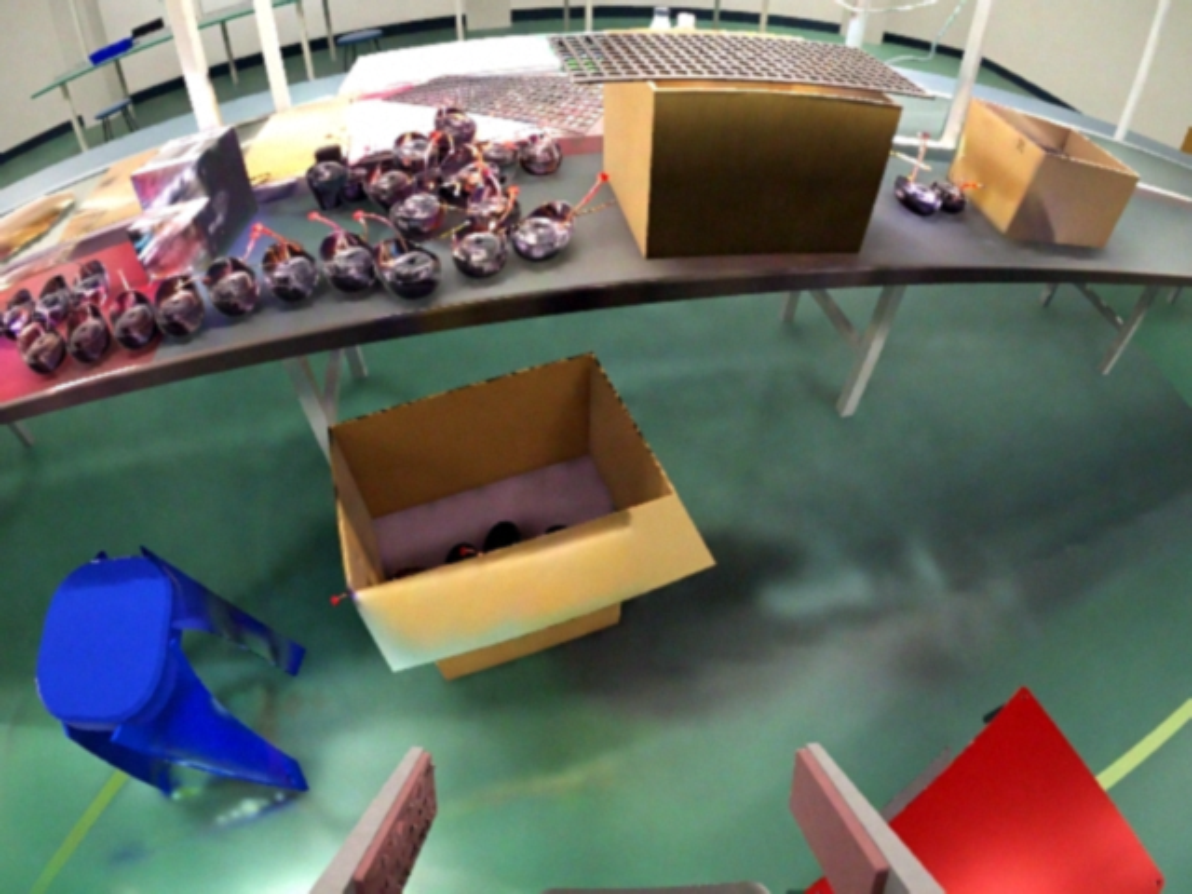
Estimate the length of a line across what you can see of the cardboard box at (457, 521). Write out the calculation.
Physical span ≈ 47.1 cm
Edges: (342, 556), (657, 461)
Span in the image = √((657 − 342)² + (556 − 461)²) = 329 px
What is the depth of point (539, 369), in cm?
97.6
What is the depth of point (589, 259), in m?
0.708
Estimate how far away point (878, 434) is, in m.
1.595
